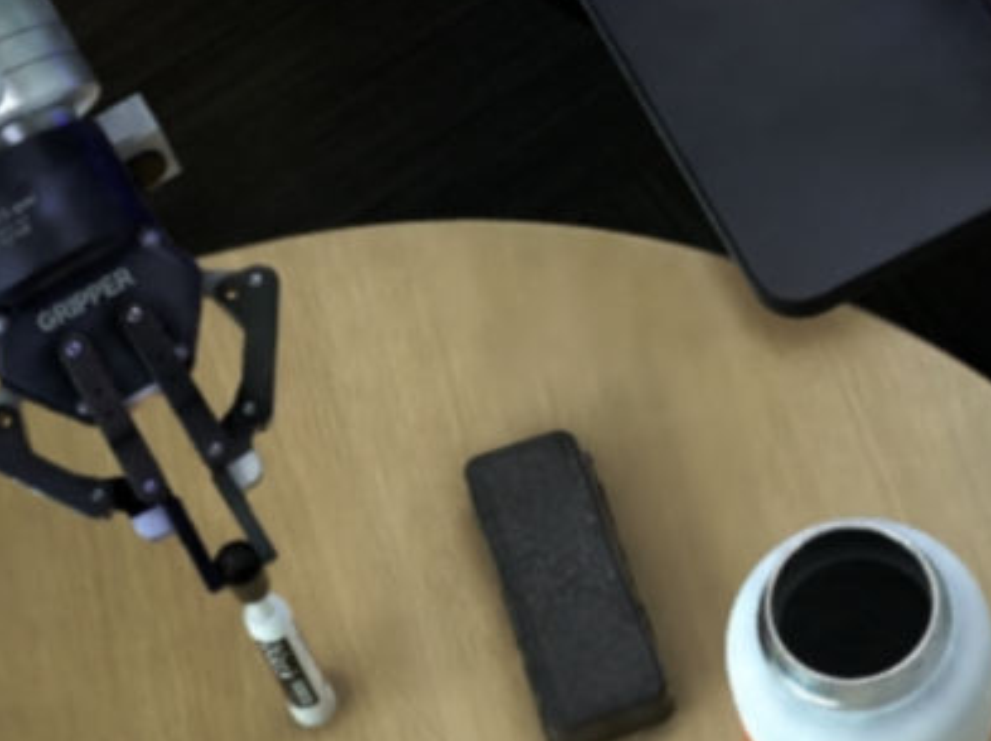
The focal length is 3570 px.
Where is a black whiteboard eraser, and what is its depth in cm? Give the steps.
Pixel: (591, 631)
Endpoints: (518, 441), (617, 737)
Apparent size = √((617 − 518)² + (737 − 441)²) = 312 px
True size ≈ 12.8 cm
Distance = focal length × true size ÷ apparent size = 3570 × 12.8 ÷ 312 = 146.5 cm
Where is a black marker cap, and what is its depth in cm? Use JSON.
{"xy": [238, 568], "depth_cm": 129.4}
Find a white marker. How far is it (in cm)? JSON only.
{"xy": [311, 686], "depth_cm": 138.9}
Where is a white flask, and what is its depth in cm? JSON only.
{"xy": [891, 694], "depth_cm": 116.4}
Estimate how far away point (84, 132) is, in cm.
130.1
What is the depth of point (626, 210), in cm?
226.9
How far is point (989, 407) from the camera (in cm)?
144.4
